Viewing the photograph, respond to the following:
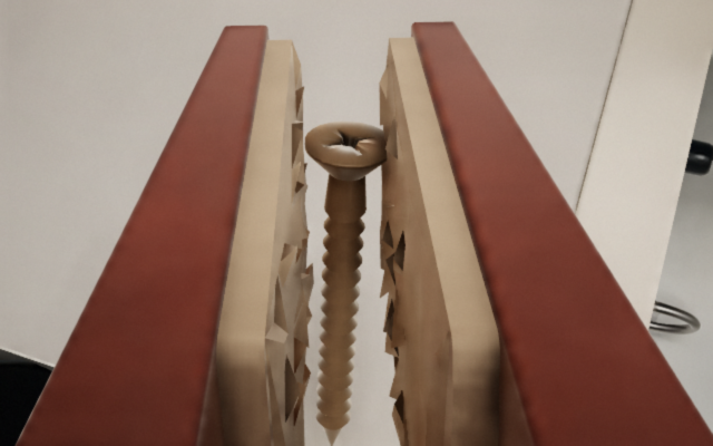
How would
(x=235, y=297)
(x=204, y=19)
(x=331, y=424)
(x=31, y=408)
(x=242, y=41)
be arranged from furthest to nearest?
(x=31, y=408) > (x=204, y=19) > (x=331, y=424) > (x=242, y=41) > (x=235, y=297)

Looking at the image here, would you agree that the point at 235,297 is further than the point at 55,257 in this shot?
No

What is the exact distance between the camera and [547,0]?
150mm

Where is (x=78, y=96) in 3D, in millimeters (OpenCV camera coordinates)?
(-55, -25, 165)

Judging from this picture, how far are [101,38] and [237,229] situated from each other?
141 mm

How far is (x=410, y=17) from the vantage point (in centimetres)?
15.5

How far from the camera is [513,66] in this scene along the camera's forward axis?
146 millimetres

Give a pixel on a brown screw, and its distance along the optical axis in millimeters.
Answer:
(347,175), 66 millimeters

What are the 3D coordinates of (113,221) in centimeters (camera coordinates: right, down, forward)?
(-4.4, 0.0, 15.2)

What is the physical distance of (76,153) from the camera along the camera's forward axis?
160 mm

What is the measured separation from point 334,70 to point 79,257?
0.057 m

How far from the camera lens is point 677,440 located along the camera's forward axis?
2.8 centimetres

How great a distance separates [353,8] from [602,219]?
0.062m

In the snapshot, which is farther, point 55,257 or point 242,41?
point 55,257

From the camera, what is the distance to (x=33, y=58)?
17.2 cm

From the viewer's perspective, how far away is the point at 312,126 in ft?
0.494

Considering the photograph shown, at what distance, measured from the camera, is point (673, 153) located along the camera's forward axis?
0.439 feet
